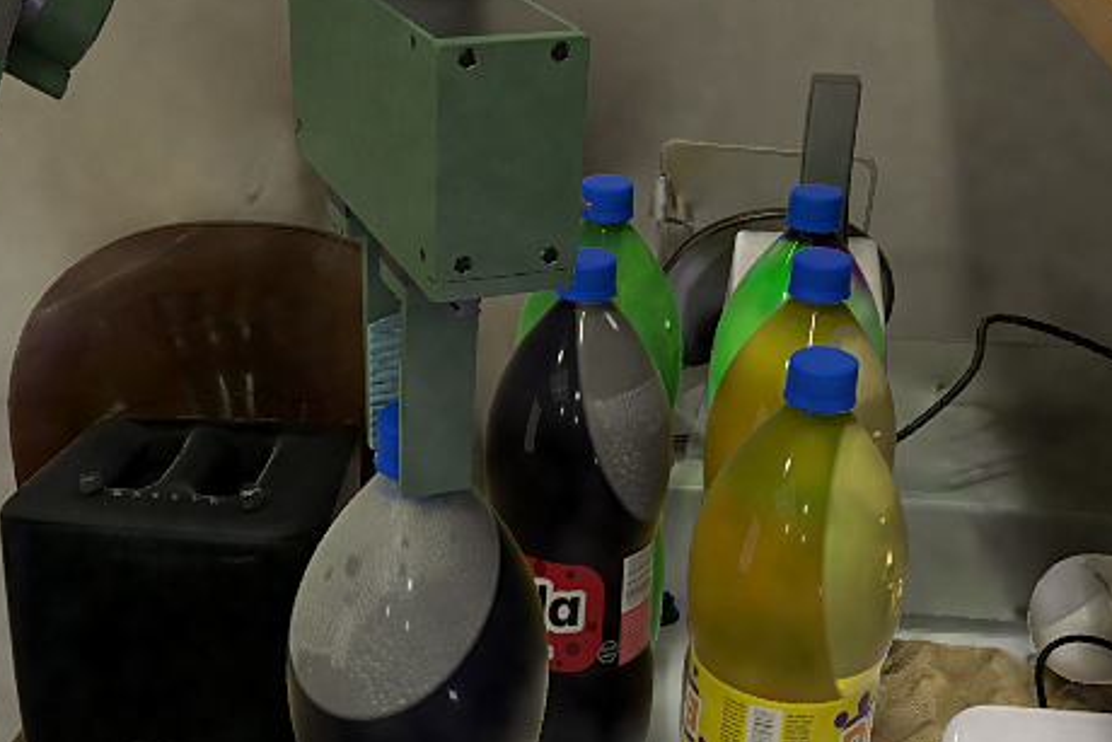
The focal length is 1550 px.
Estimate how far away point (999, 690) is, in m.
0.966
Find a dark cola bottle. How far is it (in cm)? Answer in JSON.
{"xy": [417, 588], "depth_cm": 53.0}
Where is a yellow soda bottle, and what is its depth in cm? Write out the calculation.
Location: (823, 503)
Endpoints: (689, 669), (877, 686)
Apparent size = √((877 − 689)² + (686 − 669)²) = 189 px
Actual size ≈ 8.6 cm
Distance = focal length × actual size ÷ apparent size = 1550 × 8.6 ÷ 189 = 70.5 cm
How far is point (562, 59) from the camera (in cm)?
40.5
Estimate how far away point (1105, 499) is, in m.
1.017
